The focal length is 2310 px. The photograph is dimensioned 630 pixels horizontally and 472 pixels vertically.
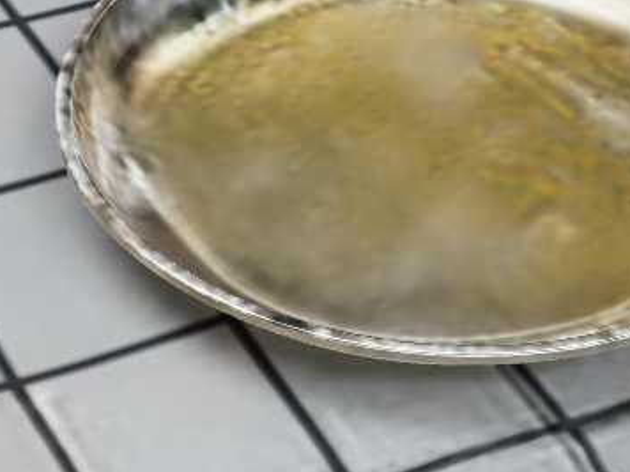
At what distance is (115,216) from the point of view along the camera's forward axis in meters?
0.392

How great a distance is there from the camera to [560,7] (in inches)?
18.28

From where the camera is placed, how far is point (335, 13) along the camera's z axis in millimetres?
463

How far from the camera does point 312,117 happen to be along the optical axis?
1.431 ft

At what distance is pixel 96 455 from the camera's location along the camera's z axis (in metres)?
0.369

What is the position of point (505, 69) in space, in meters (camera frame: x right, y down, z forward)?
(0.037, -0.032, 0.449)

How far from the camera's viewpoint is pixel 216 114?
0.437 metres

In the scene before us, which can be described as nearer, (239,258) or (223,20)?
(239,258)

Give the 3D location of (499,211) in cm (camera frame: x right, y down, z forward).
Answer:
(3.3, -0.4, 41.6)

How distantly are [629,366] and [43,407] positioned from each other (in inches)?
3.83

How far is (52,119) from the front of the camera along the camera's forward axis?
43.6 cm

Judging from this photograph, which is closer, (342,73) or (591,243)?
(591,243)

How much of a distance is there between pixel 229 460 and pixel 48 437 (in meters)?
0.029

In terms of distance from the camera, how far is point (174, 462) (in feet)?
1.207

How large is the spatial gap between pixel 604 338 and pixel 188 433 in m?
0.069

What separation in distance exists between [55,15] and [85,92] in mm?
42

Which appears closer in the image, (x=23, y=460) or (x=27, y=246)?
(x=23, y=460)
